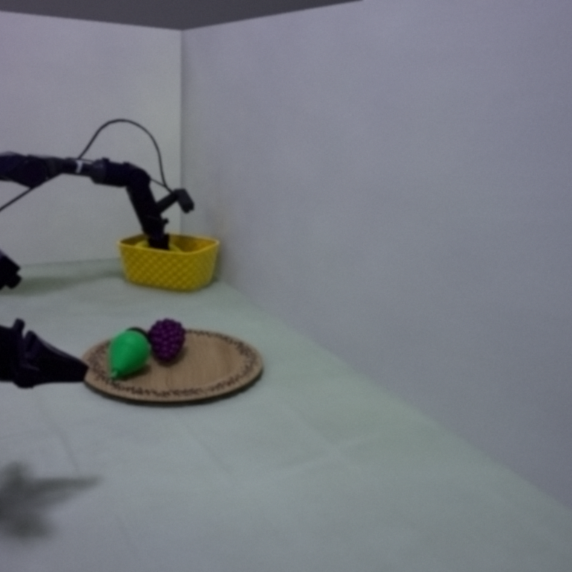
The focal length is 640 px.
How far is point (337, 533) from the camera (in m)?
0.711
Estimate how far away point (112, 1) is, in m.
2.881
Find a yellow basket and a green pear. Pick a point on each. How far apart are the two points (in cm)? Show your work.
Yellow basket: at (163, 268), depth ~ 150.8 cm
Green pear: at (132, 351), depth ~ 104.1 cm
Gap in the image plane ~ 15.5 cm
Depth gap = 150.8 - 104.1 = 46.7 cm
Total distance = sqrt(gap in the image plane**2 + depth gap**2) = sqrt(15.5**2 + 46.7**2) = 49.2 cm
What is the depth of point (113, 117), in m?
1.699
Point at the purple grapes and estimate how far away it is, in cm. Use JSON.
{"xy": [169, 339], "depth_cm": 111.4}
